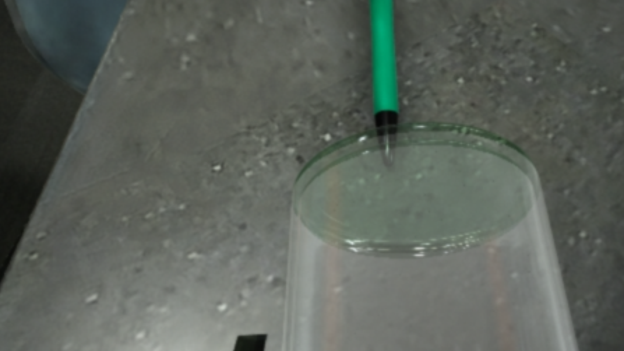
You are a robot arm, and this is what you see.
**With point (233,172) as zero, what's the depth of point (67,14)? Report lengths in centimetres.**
about 34.5 cm

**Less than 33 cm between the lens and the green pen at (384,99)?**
yep

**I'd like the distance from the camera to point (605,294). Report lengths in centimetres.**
about 22.7 cm

